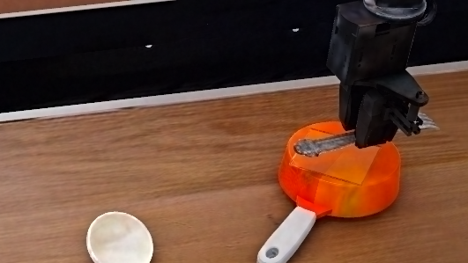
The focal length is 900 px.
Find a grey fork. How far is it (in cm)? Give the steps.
Position in the image: (310, 145)
Opposite edges: (293, 150), (355, 140)
Span in pixels = sqrt((355 - 293)^2 + (150 - 140)^2) = 63 px
True span ≈ 4.7 cm
Distance = focal length * true span / span in pixels = 900 * 4.7 / 63 = 67.1 cm
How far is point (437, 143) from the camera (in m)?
0.729
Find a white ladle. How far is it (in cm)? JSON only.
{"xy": [116, 248], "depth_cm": 63.7}
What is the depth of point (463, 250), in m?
0.638
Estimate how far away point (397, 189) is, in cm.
67.2
